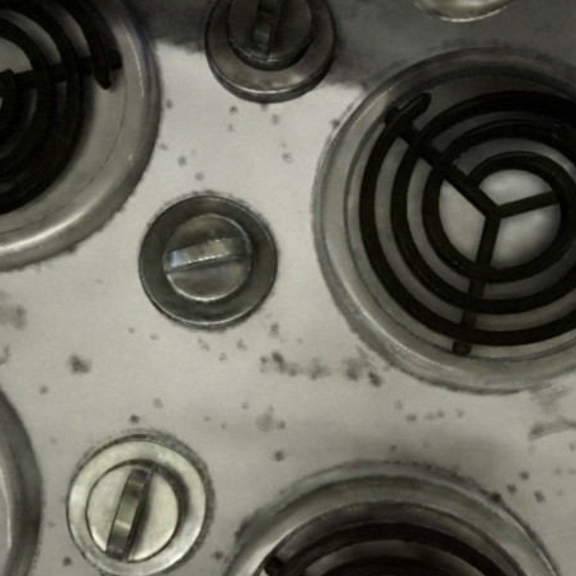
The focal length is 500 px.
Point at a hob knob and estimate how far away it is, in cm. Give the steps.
Pixel: (138, 513)
Opposite edges: (89, 533), (181, 487)
Span in pixels = √((181 - 89)² + (533 - 487)²) = 103 px
Real span ≈ 3.5 cm
Distance = focal length × real span / span in pixels = 500 × 3.5 / 103 = 17.0 cm
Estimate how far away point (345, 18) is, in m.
0.206
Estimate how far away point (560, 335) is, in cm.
18.0
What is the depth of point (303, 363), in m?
0.194
